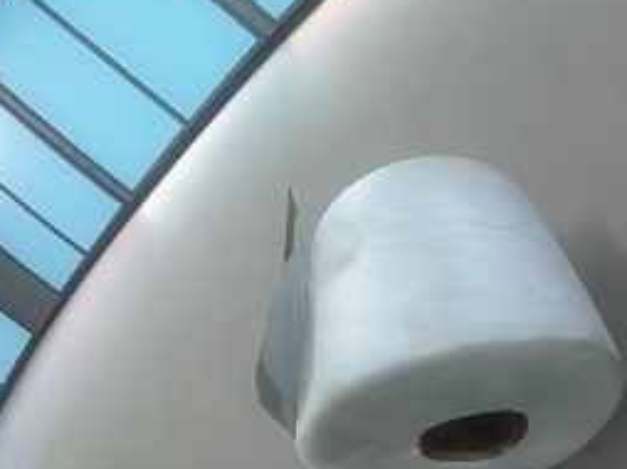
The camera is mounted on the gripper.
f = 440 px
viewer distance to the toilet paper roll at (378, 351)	11.4cm.
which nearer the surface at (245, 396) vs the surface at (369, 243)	The surface at (369, 243).
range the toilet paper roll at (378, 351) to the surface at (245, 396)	30.0cm.
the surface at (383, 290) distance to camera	13.0cm.
